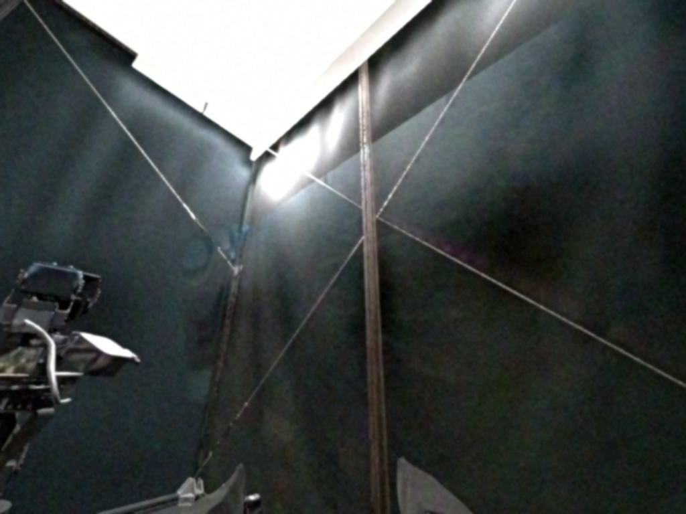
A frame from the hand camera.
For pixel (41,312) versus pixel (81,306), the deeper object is pixel (81,306).
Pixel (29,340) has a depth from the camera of 306 mm.
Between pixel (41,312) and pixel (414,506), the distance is 436 mm.
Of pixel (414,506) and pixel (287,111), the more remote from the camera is pixel (287,111).
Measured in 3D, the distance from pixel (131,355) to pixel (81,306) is 105 mm.
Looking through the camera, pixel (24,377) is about 285 mm away.
